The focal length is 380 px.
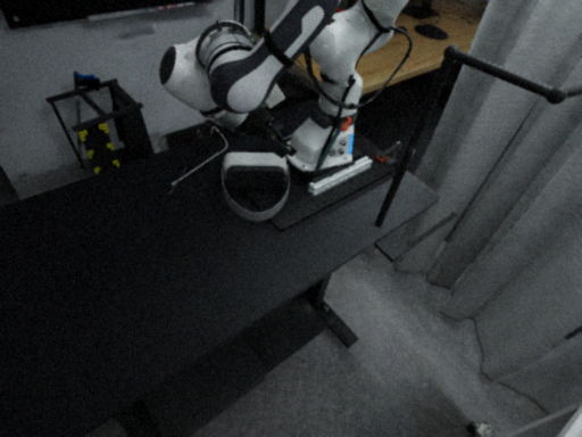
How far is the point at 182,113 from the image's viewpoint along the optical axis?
259.7cm

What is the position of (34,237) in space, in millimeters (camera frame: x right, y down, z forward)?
(-611, 45, 895)

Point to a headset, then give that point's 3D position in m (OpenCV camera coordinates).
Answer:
(259,170), at (-0.084, -0.130, 1.007)

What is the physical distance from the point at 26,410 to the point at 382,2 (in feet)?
3.35

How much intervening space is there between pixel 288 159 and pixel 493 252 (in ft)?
3.33

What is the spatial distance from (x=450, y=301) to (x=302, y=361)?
79.2 cm

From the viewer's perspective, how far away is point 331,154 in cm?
107.1

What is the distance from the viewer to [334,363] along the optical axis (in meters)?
1.80

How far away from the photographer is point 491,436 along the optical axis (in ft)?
5.16

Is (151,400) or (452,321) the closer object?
(151,400)

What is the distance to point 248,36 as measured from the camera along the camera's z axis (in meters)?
0.64

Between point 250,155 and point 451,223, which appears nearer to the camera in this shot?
point 250,155

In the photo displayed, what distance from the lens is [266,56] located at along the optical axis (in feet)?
1.93

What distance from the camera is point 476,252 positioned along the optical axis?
1796 millimetres

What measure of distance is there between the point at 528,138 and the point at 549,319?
2.219ft

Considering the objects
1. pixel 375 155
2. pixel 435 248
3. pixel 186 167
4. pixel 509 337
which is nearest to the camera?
pixel 186 167

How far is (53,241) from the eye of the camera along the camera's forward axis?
89.2cm

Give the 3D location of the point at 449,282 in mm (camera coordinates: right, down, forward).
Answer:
(857, 347, 2027)
